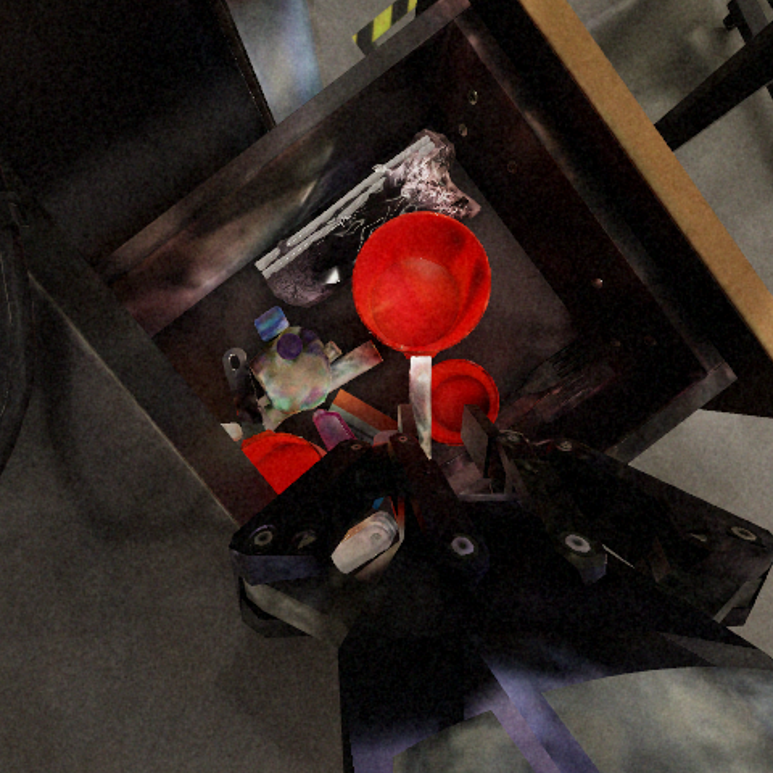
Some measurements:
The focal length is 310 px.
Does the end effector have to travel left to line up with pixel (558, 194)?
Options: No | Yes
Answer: No
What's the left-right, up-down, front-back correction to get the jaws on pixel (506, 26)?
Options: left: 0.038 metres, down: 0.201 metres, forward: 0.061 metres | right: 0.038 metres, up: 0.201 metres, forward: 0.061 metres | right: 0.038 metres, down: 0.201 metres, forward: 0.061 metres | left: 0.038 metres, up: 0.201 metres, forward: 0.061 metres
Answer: right: 0.038 metres, up: 0.201 metres, forward: 0.061 metres
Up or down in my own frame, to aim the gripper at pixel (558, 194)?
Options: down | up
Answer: up
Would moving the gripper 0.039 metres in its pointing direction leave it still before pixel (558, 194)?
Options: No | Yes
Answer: Yes
